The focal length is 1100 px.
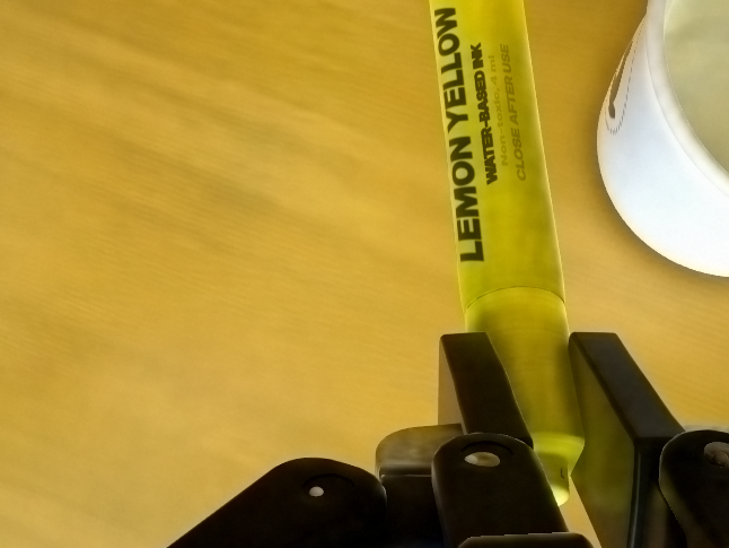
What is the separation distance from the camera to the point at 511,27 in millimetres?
205

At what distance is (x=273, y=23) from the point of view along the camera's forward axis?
33.9 centimetres

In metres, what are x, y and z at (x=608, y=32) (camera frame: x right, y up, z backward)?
(0.074, 0.074, -0.343)

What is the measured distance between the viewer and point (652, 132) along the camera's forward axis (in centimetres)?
26.8

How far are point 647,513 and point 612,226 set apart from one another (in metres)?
0.20

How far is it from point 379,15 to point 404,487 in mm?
236

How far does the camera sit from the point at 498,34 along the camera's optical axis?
0.663ft

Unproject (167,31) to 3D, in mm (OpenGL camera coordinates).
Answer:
(-61, 75, -337)

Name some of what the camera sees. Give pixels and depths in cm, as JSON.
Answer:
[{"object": "yellow cylinder", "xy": [486, 98], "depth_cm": 19.4}]

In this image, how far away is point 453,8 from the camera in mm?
208

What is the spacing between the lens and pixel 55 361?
318 mm

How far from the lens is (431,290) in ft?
1.07

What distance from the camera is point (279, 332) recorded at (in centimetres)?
32.2
